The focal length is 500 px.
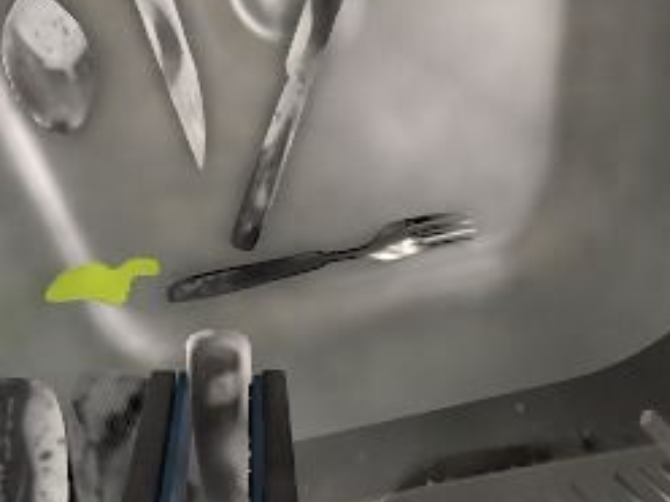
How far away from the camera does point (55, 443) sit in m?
0.176

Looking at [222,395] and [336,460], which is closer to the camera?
[222,395]

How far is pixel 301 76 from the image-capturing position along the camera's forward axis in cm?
25.9

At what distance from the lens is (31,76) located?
0.748 feet

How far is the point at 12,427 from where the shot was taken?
0.164 meters

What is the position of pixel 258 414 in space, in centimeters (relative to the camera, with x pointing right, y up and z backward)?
(-1.9, -3.8, -11.0)

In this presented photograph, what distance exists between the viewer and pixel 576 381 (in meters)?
0.275

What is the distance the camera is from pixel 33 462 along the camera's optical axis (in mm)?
173

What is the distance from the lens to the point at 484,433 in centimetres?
25.5

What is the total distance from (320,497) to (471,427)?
8.3 centimetres

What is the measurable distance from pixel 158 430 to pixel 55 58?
0.208 m

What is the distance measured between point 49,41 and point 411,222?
21.5 centimetres

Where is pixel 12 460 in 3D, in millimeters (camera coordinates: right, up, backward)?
(-125, -81, -168)

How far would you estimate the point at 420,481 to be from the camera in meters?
0.237

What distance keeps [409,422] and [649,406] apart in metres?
0.107
